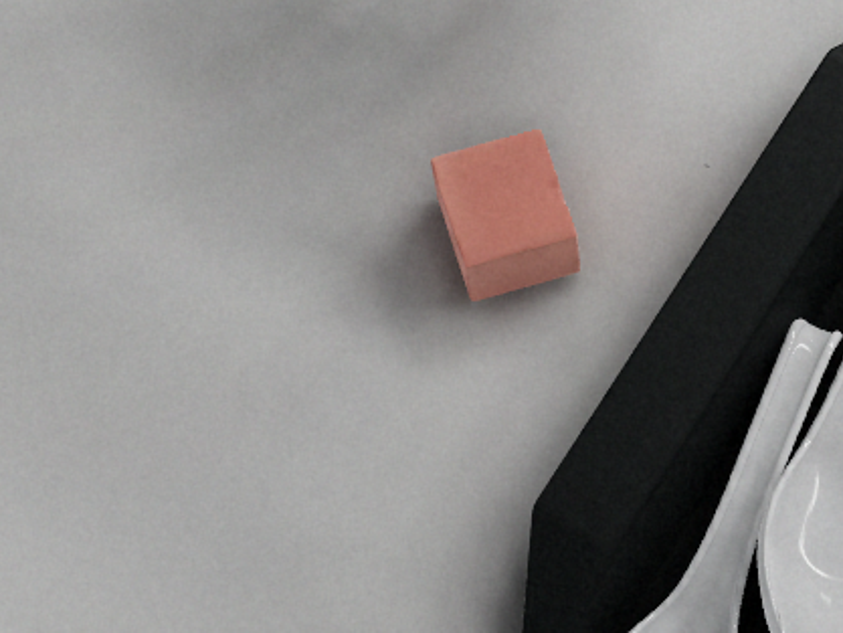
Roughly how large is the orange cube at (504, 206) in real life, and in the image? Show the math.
Real size ~ 4.7 cm
Opposite edges: (484, 143), (529, 286)
Apparent size = sqrt((529 - 484)**2 + (286 - 143)**2) = 150 px
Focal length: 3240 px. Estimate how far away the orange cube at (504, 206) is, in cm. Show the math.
Depth = focal length * real size / apparent size = 3240 * 4.7 / 150 = 101.5 cm
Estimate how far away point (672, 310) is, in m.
0.933
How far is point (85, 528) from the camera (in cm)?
93.8
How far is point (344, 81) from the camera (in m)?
0.994
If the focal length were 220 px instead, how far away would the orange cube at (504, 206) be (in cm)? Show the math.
Depth = focal length * real size / apparent size = 220 * 4.7 / 150 = 6.9 cm
